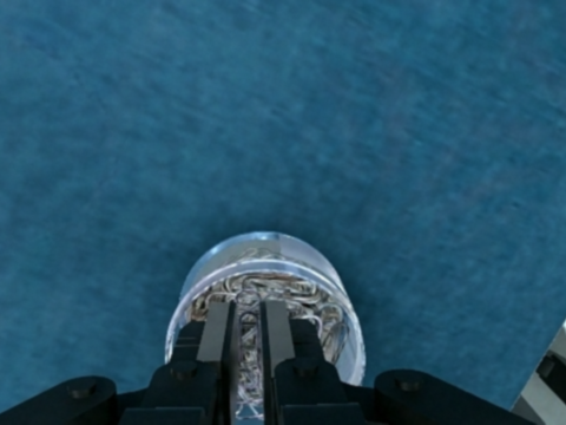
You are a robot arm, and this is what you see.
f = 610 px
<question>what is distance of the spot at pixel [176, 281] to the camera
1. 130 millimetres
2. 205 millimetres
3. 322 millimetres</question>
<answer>2</answer>
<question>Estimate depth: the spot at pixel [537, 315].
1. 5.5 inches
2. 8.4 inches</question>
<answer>2</answer>
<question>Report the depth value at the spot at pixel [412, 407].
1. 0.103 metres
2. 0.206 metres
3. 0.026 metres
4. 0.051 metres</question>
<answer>1</answer>
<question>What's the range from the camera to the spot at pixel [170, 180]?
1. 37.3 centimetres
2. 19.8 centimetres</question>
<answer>2</answer>
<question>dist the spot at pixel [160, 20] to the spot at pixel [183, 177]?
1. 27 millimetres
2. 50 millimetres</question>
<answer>2</answer>
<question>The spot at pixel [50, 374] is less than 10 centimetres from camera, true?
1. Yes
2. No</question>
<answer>2</answer>
